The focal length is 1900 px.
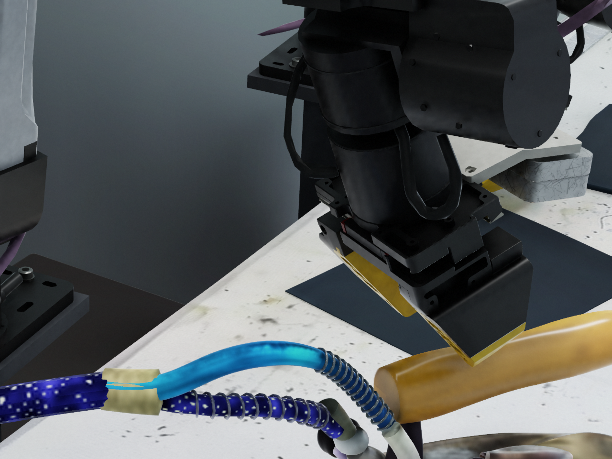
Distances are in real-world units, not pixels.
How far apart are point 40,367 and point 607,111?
3.454 ft

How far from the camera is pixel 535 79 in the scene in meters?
0.859

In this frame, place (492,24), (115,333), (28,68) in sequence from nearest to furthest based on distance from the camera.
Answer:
(492,24), (28,68), (115,333)

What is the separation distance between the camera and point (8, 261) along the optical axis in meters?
1.182

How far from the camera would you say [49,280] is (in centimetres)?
129.3

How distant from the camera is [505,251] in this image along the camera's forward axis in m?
0.945

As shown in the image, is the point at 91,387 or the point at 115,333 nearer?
the point at 91,387

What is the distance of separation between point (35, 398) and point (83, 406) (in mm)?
24

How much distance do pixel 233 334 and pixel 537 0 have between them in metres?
0.469

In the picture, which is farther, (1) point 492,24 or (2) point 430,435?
(2) point 430,435

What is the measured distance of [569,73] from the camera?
881 millimetres

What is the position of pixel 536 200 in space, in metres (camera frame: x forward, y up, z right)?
(0.976, 0.015, 0.119)

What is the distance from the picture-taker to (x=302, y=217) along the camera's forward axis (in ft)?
4.664

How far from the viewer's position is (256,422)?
1165 millimetres

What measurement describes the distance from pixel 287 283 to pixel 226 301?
0.166 feet

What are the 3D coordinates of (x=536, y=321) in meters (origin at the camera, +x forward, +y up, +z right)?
(1.293, -0.062, 0.157)

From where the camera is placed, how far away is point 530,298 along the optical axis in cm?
132.1
